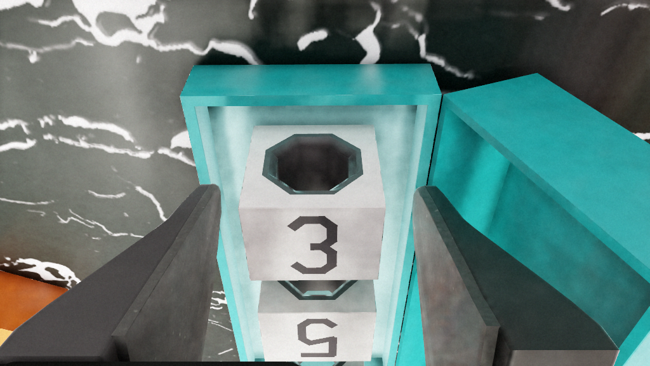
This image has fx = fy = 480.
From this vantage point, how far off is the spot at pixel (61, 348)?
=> 94 millimetres
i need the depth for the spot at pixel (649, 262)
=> 103 millimetres
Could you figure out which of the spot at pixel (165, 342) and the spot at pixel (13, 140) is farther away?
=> the spot at pixel (13, 140)
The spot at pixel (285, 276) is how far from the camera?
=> 170 millimetres
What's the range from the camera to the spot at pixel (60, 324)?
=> 100 millimetres
